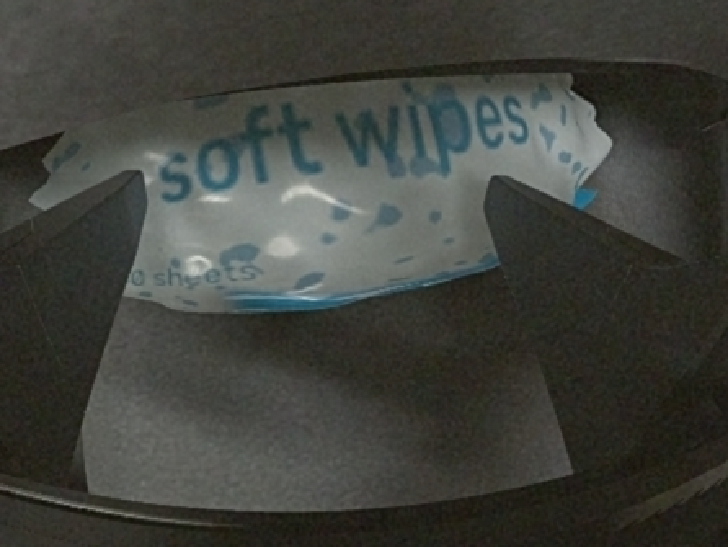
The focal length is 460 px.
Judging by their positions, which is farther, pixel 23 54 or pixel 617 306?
pixel 617 306

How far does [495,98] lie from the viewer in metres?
0.145

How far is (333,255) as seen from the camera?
0.446 ft

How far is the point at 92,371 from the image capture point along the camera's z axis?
7.8 centimetres

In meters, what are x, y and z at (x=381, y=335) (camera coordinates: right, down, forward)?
(0.006, 0.022, 0.164)

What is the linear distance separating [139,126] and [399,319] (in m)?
0.111

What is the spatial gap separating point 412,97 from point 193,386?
12.2 cm

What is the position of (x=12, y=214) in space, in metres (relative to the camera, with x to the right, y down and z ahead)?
(-0.147, -0.020, 0.151)

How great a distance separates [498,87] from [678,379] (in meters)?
0.118

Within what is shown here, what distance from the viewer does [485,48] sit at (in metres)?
0.071

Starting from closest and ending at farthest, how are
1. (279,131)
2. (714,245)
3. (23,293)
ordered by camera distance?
(23,293) < (279,131) < (714,245)

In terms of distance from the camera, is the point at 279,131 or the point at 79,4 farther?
the point at 279,131

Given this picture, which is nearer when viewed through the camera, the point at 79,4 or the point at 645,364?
the point at 79,4

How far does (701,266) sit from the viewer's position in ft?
0.182

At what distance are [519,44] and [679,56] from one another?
5.5 centimetres

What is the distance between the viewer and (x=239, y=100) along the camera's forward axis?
0.129 m

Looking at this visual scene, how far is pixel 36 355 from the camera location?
0.191 feet

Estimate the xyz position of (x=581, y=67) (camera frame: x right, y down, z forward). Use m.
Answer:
(0.058, -0.049, 0.100)

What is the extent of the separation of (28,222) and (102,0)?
0.145 ft

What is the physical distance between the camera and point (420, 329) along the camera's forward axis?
0.167 m

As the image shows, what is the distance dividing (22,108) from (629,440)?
0.370ft

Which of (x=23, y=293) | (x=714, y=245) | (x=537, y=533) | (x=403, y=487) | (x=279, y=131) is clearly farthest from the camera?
(x=714, y=245)

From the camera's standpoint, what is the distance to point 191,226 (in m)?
0.125
